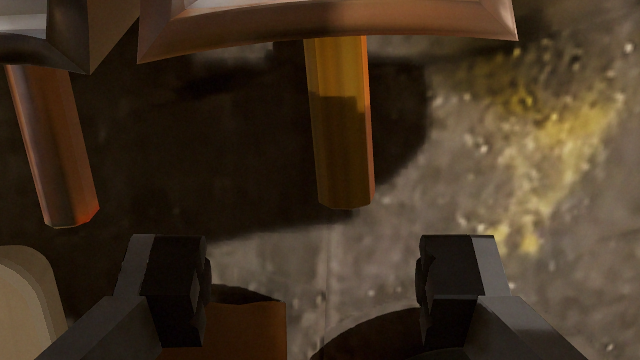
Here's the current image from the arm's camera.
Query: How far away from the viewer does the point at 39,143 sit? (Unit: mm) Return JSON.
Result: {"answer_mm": 217}
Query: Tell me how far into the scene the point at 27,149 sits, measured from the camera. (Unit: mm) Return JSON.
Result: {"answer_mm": 221}
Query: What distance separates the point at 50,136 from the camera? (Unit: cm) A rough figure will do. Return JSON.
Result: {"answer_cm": 22}
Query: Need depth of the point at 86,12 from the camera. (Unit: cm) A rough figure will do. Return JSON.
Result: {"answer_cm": 15}
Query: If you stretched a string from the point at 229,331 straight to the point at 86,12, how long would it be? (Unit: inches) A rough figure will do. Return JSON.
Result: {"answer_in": 7}
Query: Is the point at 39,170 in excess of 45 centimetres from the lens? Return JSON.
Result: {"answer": false}
